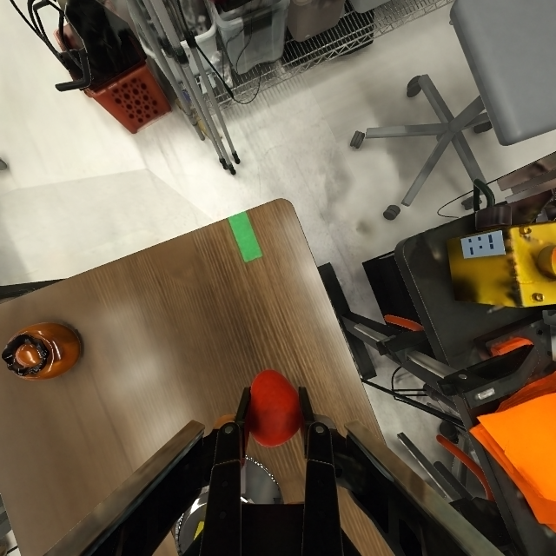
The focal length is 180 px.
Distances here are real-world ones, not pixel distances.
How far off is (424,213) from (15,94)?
90.29 inches

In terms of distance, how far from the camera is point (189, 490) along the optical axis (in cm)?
7.4

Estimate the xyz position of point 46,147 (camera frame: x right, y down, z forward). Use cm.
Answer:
(-124.2, -70.2, 94.2)

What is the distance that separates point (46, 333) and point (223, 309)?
0.187 metres

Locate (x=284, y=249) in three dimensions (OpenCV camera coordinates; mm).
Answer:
(8, -35, 217)

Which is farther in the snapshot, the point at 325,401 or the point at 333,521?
the point at 325,401

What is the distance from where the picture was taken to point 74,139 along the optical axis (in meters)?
0.943

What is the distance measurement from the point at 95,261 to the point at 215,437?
1257 mm

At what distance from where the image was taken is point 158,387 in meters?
0.212

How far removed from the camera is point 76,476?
0.688 feet

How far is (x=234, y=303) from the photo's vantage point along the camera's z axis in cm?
21.5

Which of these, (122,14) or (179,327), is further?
(122,14)

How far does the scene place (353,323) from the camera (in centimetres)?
72.9

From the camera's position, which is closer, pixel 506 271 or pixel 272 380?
pixel 272 380

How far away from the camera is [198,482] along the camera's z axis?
0.250ft

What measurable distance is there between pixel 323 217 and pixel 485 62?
626 mm

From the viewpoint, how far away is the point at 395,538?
0.068 m
